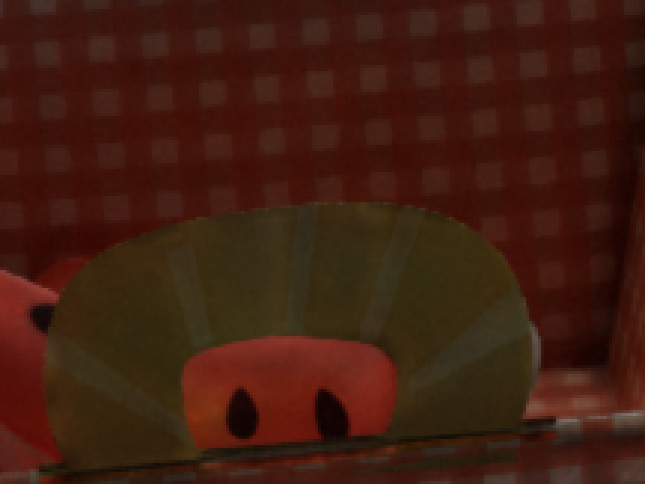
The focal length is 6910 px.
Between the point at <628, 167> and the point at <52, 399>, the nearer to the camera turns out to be the point at <52, 399>.
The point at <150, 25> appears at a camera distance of 53.3 inches.
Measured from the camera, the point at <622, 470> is 44.1 inches away.
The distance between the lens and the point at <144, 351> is 44.0 inches.
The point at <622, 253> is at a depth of 53.6 inches.
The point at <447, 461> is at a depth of 44.0 inches.
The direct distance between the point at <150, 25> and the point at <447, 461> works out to 10.1 inches.
